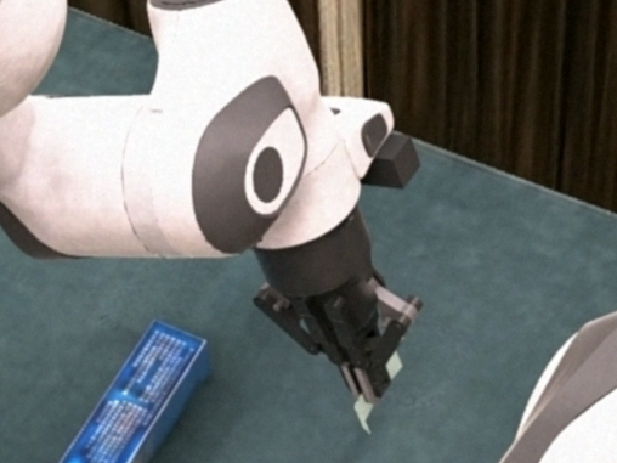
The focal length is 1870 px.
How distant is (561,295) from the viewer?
145.9 centimetres

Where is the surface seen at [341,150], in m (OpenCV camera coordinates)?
(0.021, -0.051, 1.170)

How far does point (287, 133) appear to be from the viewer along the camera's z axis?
1.083m

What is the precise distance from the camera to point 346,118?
1.206 meters

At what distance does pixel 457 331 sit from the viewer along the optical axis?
4.723 feet

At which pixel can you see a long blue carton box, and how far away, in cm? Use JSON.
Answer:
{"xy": [135, 390], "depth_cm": 136.4}

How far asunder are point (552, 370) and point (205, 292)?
0.830 meters

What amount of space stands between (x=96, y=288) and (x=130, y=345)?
0.067 metres

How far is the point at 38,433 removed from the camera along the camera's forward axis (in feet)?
4.565

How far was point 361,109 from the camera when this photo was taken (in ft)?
3.993

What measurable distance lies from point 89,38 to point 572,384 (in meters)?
1.109

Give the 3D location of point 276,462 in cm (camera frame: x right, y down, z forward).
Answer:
(-2.3, 16.8, 136.5)

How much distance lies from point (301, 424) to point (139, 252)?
339 mm

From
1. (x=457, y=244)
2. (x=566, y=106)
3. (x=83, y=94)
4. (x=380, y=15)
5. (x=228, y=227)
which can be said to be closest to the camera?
(x=228, y=227)

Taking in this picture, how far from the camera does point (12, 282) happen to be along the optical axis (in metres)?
1.493

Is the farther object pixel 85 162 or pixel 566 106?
pixel 566 106

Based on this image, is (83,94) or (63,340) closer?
(63,340)

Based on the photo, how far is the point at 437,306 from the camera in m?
1.457
